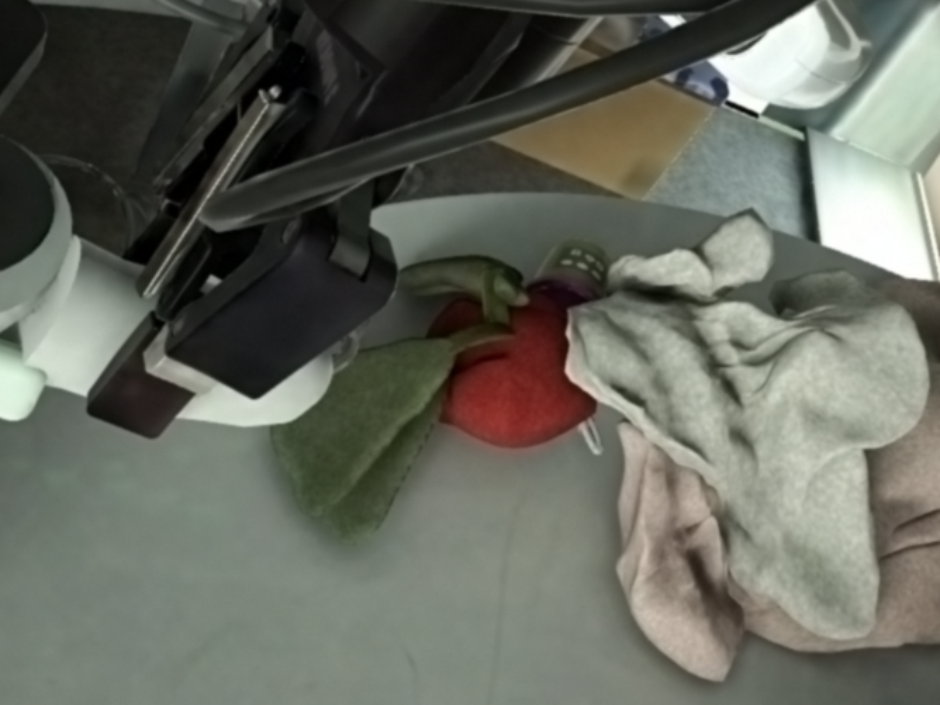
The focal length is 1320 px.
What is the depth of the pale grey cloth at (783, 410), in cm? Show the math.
Actual size ≈ 12.3 cm
Endpoints: (703, 477), (907, 309)
Size in the image = √((907 − 703)² + (477 − 309)²) = 264 px
Distance = focal length × actual size ÷ size in the image = 1320 × 12.3 ÷ 264 = 61.5 cm
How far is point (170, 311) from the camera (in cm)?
33.1
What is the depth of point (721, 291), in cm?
63.9
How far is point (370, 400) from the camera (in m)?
0.578
